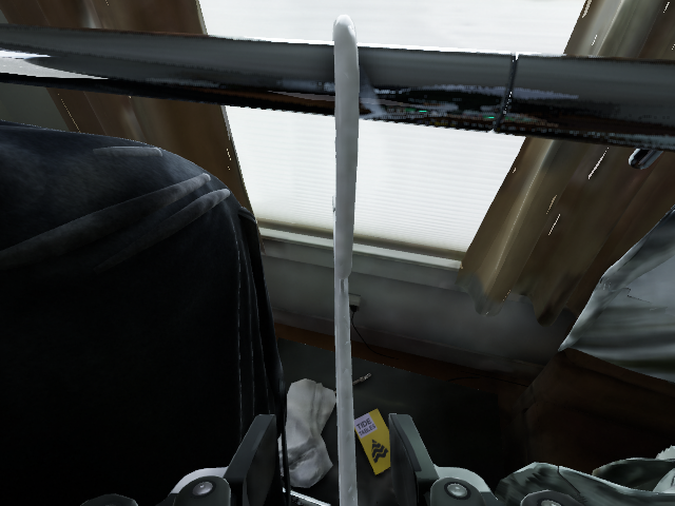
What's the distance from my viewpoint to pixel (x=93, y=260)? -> 23.0 centimetres
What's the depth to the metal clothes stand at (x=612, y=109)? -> 8.4 centimetres
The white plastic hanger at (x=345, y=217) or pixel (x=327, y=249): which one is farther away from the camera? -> pixel (x=327, y=249)
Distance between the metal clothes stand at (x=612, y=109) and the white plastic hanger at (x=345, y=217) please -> 7.9 centimetres
